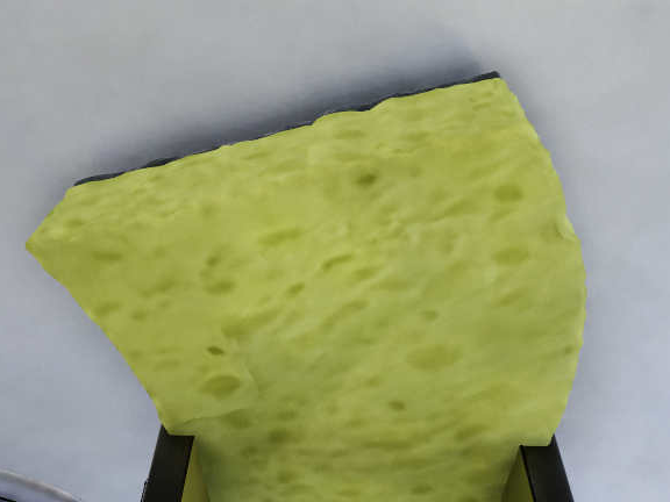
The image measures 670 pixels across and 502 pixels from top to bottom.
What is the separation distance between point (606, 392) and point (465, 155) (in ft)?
0.299

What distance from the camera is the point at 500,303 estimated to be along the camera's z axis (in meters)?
0.090

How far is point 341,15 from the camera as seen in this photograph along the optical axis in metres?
0.101

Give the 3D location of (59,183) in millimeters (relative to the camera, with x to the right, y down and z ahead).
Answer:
(-50, -12, 119)

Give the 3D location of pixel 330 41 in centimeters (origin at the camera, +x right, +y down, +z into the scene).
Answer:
(-0.1, -3.3, 10.3)

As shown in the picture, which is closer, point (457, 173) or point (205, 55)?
point (457, 173)

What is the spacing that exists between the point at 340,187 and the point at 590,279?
6.9 cm

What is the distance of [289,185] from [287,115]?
33 mm

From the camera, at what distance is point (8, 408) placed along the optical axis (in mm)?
154

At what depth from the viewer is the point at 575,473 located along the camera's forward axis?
16.0 centimetres

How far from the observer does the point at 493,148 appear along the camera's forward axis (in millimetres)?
77

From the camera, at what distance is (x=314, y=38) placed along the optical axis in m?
0.103

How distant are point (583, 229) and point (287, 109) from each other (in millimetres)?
59

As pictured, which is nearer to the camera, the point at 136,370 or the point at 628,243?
the point at 136,370

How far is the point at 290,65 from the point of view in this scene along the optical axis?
0.105 metres

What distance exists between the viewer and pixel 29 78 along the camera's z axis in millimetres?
108

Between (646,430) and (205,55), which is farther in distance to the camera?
(646,430)
